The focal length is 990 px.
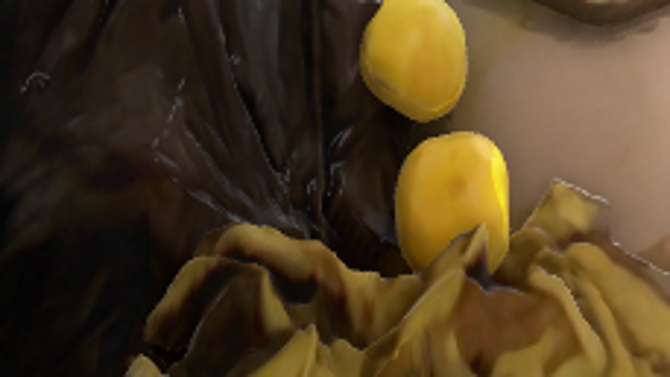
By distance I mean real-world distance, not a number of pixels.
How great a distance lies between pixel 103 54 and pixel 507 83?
0.642 feet

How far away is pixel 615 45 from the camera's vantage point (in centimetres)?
48.9

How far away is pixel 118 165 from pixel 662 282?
242mm

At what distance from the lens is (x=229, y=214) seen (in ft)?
1.395

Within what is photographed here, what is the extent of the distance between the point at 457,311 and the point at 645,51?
0.174 m

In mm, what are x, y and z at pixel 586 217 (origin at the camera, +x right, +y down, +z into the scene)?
(117, 14, 453)

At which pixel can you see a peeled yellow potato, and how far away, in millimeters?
[416,45], 461 millimeters

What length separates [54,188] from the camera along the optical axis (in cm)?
42.4

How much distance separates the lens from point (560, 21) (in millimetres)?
501

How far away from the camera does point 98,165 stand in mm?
415

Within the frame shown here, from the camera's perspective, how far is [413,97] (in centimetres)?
46.4

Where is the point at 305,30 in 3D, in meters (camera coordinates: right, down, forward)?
(-0.013, -0.075, 0.469)

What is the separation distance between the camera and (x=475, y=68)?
50.2 cm

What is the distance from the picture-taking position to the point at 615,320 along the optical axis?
435 mm

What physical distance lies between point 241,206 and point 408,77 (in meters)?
0.100
